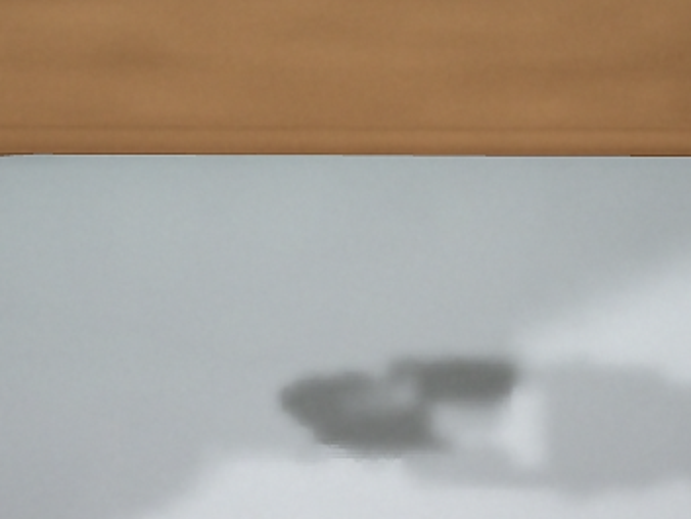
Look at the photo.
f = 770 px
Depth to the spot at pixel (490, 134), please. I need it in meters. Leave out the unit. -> 0.080
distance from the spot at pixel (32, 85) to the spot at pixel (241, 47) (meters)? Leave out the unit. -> 0.021
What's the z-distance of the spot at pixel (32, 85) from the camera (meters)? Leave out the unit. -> 0.076
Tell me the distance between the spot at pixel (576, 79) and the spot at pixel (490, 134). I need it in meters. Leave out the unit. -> 0.010
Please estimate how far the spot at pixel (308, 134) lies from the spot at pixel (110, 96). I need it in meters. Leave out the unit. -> 0.020
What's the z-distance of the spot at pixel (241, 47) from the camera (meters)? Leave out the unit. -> 0.074
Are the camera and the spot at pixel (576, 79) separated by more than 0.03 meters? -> Yes
